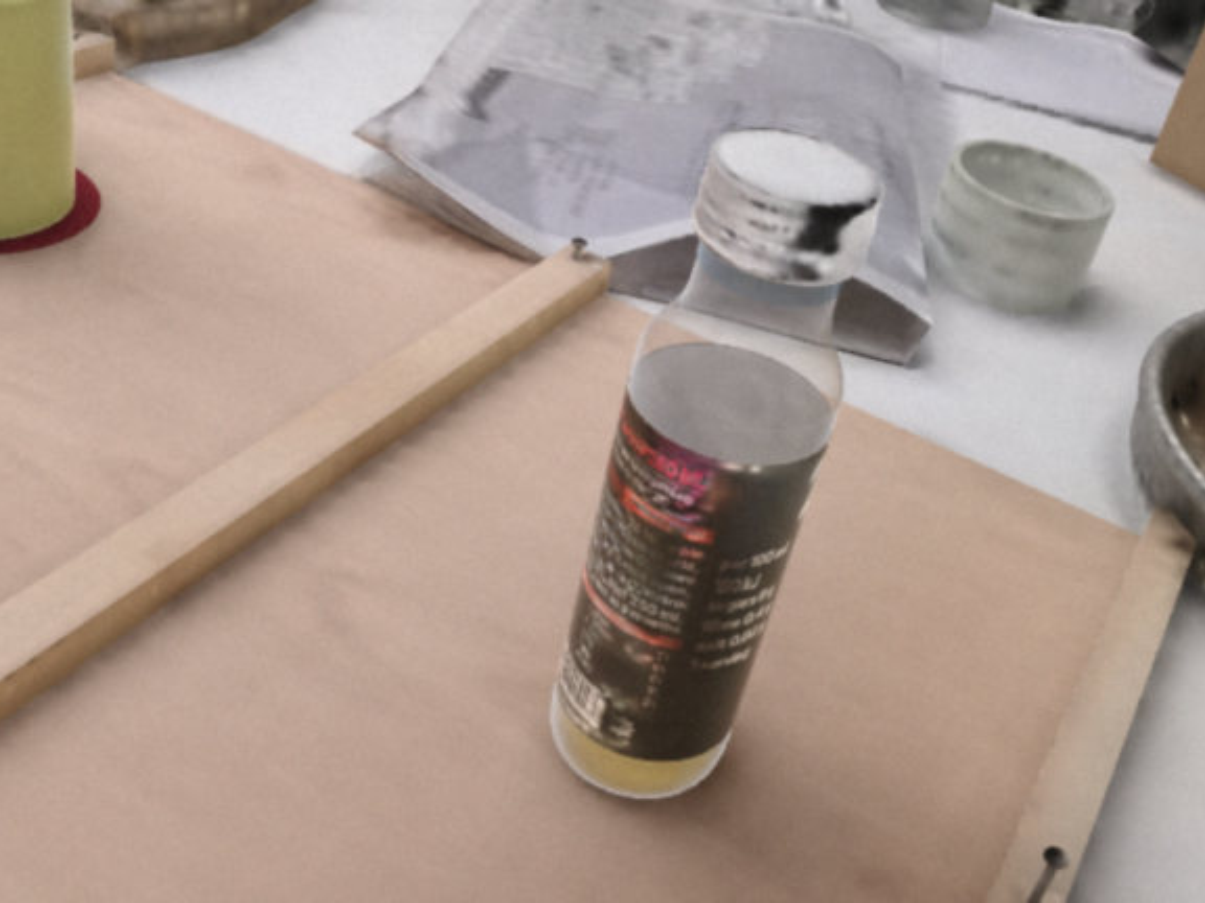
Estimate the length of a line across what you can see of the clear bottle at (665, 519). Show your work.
True size ≈ 5.2 cm
Edge pixels: (598, 499), (790, 556)
Size in pixels = sqrt((790 - 598)^2 + (556 - 499)^2) = 200 px
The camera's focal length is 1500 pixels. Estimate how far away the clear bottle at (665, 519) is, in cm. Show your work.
Distance = focal length * true size / size in pixels = 1500 * 5.2 / 200 = 39.0 cm
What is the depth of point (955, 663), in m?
0.51
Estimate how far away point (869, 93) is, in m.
0.87
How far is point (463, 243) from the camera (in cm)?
65.9
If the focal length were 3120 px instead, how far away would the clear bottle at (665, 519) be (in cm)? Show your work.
Distance = focal length * true size / size in pixels = 3120 * 5.2 / 200 = 81.1 cm
